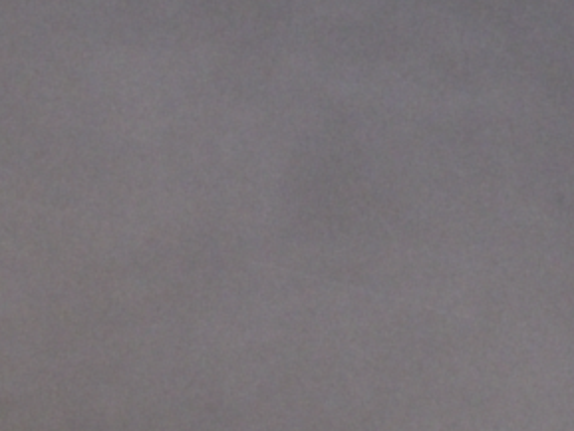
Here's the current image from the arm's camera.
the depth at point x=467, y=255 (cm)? The depth is 24.7 cm.
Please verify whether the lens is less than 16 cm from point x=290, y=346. no
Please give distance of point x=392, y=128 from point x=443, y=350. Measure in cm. About 4.0 cm apart.
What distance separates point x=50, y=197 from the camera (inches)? 8.6 in.
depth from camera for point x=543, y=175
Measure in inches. Depth: 9.7 in.
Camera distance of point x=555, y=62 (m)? It's about 0.238 m away.
